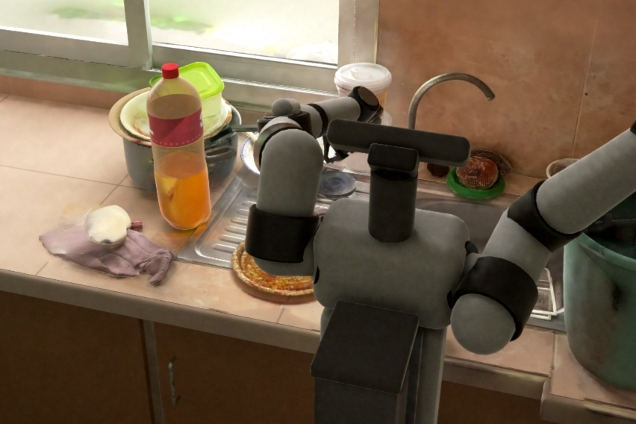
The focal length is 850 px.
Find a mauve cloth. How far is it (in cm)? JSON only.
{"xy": [104, 257], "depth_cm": 166.5}
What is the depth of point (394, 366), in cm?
100.7
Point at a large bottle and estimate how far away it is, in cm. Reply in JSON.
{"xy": [189, 187], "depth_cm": 169.7}
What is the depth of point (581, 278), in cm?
136.7
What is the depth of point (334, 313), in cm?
108.6
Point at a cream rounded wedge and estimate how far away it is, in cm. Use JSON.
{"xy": [98, 228], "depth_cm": 165.5}
